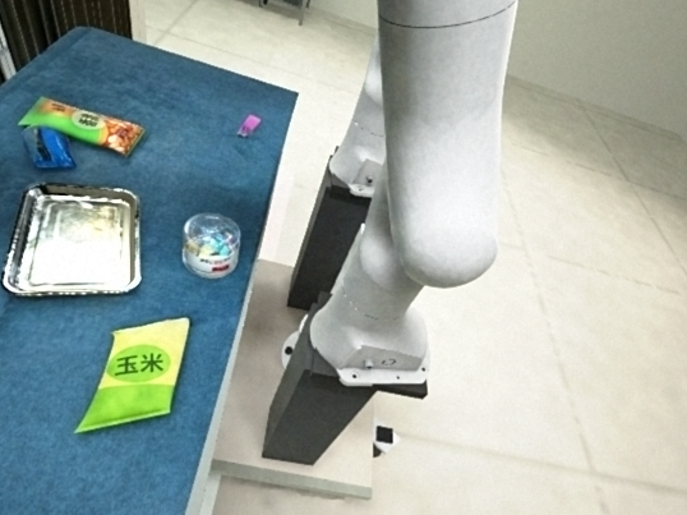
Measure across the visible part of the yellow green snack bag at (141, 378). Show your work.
Real size ≈ 10.0 cm
Edges: (106, 365), (173, 390)
Size in pixels = √((173 - 106)² + (390 - 365)²) = 72 px
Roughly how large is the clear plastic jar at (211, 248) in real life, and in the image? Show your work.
Real size ≈ 11.0 cm
Edges: (211, 213), (211, 273)
Size in pixels = 273 - 213 = 60 px
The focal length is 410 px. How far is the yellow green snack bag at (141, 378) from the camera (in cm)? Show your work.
Depth = focal length · real size / size in pixels = 410 · 10.0 / 72 = 56.9 cm
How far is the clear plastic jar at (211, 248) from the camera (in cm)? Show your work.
Depth = focal length · real size / size in pixels = 410 · 11.0 / 60 = 75.2 cm
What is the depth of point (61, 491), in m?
0.502
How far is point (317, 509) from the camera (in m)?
1.229
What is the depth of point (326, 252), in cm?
118.6
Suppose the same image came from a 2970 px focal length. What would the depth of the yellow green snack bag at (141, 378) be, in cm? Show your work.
Depth = focal length · real size / size in pixels = 2970 · 10.0 / 72 = 412.5 cm
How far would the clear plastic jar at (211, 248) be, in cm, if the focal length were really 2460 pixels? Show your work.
Depth = focal length · real size / size in pixels = 2460 · 11.0 / 60 = 451.0 cm
